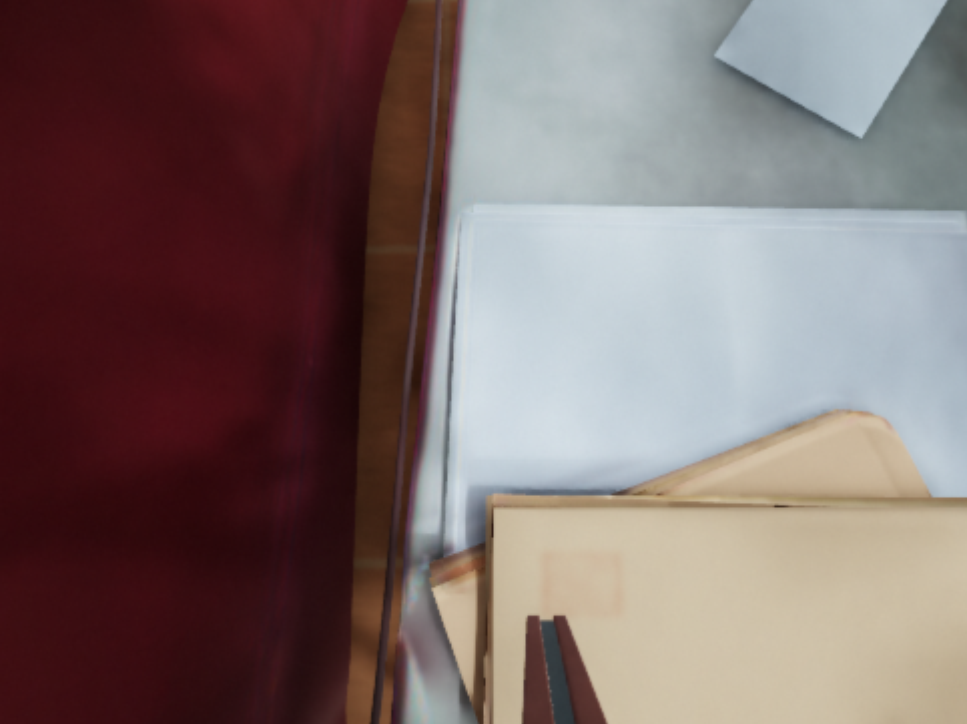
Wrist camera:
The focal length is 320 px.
Operator: Quick sanity check: is the surface at (819,215) closer than 15 inches to the end effector tips?
Robot: Yes
Operator: I'm teleoperating. How do I nudge the gripper in its own frame to get to the tan envelope @ (715,498) in inches?
Robot: Right: 3.4 inches; up: 1.5 inches; forward: 1.9 inches
Operator: how much to move the arm left or right and up or down so it lines up with the large paper sheet @ (456,468)
[inches]
Robot: Left: 1.6 inches; up: 1.9 inches
